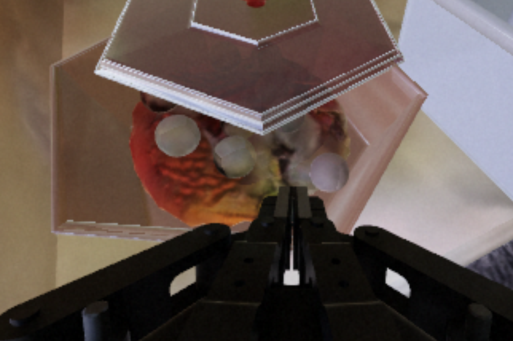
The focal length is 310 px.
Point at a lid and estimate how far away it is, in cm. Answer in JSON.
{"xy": [309, 48], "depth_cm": 22.8}
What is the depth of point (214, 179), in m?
0.20
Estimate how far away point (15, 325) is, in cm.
6.4
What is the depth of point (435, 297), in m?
0.08
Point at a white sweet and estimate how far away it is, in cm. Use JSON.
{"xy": [184, 137], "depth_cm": 18.8}
